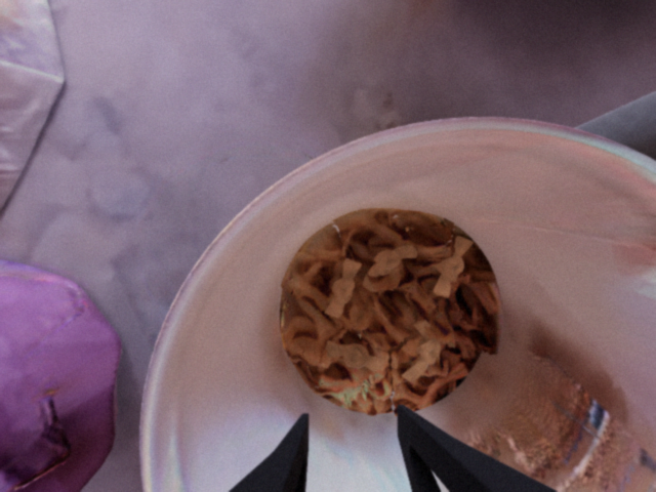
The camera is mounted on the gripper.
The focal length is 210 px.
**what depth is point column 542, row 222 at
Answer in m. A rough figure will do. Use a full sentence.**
Looking through the camera, point column 542, row 222 is about 0.15 m away.

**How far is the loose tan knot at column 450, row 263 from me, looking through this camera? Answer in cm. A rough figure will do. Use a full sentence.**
The distance between the lens and the loose tan knot at column 450, row 263 is 22 cm.

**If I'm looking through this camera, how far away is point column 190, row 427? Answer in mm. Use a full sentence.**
Point column 190, row 427 lies at roughly 115 mm from the camera.

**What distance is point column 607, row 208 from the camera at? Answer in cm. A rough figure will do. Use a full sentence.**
Point column 607, row 208 lies at roughly 11 cm from the camera.

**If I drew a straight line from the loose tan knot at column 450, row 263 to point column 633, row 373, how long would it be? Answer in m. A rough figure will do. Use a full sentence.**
The loose tan knot at column 450, row 263 and point column 633, row 373 sit about 0.13 m from each other.

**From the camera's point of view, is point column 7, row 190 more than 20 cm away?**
yes

